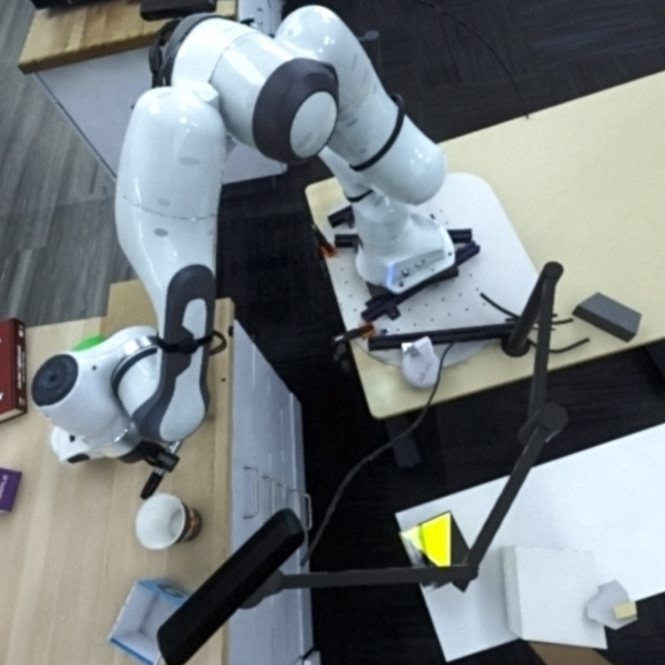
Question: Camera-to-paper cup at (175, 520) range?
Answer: Around 871 mm

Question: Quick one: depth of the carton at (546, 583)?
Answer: Around 858 mm

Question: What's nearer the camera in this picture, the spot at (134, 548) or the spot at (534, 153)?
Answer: The spot at (134, 548)

